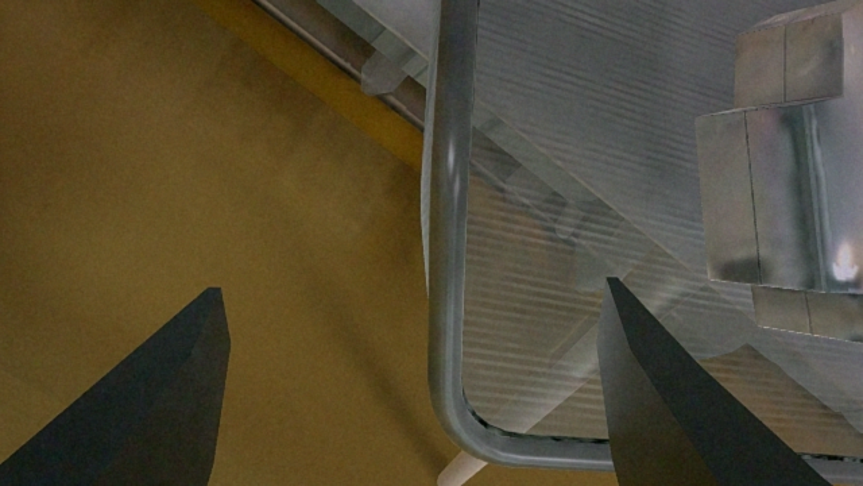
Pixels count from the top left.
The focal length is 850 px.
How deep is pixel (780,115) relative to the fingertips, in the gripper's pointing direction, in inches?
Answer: 2.5 inches
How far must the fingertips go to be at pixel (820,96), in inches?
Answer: 4.3 inches
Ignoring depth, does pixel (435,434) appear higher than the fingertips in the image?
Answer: no
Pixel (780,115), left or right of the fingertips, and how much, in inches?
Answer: 2.7 inches to the right
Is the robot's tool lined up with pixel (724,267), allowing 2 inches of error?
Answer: no
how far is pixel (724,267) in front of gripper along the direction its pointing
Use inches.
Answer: 2.2 inches
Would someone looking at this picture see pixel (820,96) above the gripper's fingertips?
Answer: yes
